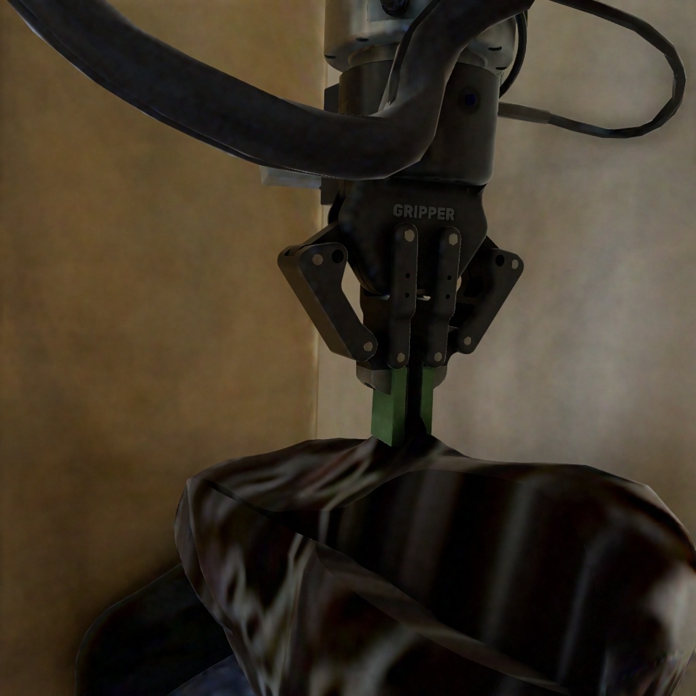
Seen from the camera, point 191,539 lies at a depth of 37.0 centimeters.
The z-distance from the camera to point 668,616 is 23.2 centimeters.
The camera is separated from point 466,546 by 25.6 centimeters.
